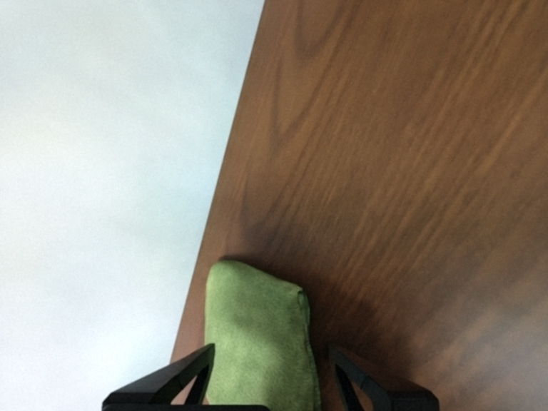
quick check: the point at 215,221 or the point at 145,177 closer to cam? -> The point at 145,177.
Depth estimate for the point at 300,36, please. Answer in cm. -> 18.8 cm.
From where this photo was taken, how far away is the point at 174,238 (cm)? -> 27.2 cm.
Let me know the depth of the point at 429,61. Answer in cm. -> 11.6 cm.
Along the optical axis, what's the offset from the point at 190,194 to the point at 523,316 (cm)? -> -17.6 cm.
